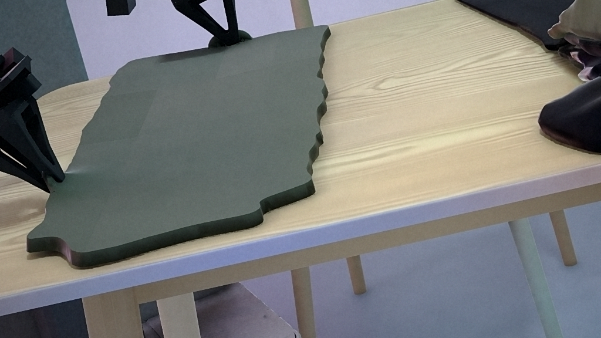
How far away does the dark olive slab at pixel (x=142, y=184) sit from the point where this was shot? I need it in cm. Reply in plain English.
Roughly 140 centimetres from the viewpoint.
Verify: point (x=256, y=165) has smaller depth from the camera than point (x=398, y=64). Write 1 for yes and 0 for no.
1
What is the depth value of point (x=524, y=74)? I need it in cm. Reply in plain English.
It's 148 centimetres away.
quick check: point (x=547, y=322) or point (x=127, y=190) closer to cam? Reply in plain English.
Looks like point (x=127, y=190).
